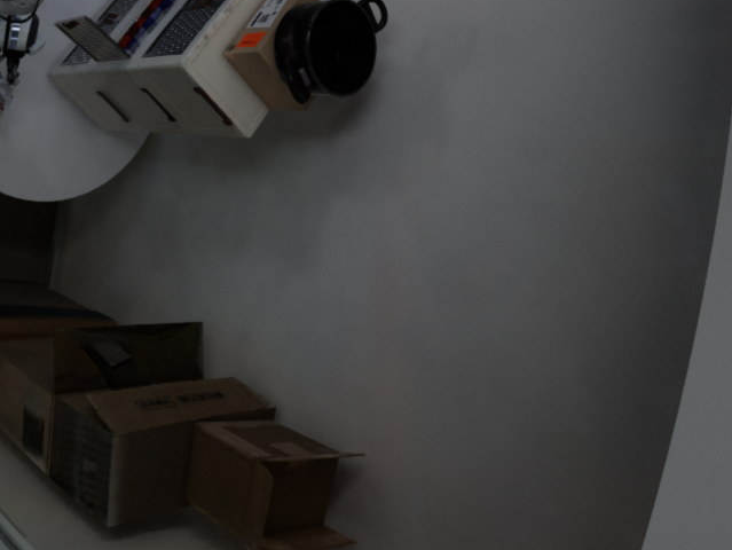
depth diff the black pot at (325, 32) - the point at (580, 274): 0.3 metres
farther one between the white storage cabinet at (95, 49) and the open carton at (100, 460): the white storage cabinet
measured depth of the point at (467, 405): 1.8 metres
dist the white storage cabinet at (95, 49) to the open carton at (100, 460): 1.2 metres
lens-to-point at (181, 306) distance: 2.5 metres
